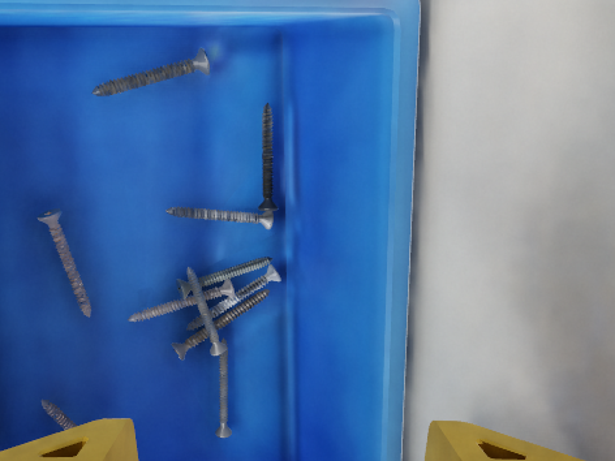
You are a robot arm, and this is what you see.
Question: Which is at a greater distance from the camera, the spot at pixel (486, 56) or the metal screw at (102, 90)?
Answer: metal screw at (102, 90)

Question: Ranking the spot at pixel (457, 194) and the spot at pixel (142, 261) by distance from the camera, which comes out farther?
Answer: spot at pixel (142, 261)

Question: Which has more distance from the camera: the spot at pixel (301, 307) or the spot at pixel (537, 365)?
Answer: spot at pixel (301, 307)

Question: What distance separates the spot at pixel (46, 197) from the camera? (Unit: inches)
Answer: 5.5

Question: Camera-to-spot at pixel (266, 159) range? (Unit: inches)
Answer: 6.3

